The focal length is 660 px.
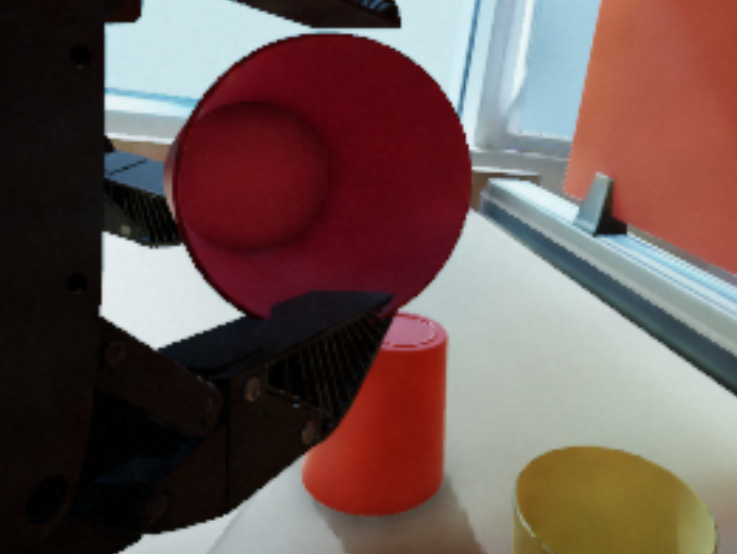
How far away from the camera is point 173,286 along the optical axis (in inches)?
24.90

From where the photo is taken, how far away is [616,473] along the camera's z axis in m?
0.280

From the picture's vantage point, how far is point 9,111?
0.076 m

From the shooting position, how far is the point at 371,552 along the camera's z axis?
0.350 meters

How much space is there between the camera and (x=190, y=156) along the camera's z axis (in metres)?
0.238

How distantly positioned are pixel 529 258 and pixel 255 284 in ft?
2.104

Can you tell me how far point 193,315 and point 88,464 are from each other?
46.6 centimetres

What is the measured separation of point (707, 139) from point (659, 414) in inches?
11.29

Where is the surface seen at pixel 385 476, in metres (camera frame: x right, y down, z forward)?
(0.016, 0.094, 0.367)

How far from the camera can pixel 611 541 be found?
285 millimetres

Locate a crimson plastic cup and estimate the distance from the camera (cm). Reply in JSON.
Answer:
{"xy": [283, 221], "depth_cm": 25.3}

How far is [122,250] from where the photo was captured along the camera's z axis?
70.5cm

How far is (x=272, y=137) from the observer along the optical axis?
0.246 m

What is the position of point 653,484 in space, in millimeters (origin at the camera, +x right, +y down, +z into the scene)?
(118, 85, 272)
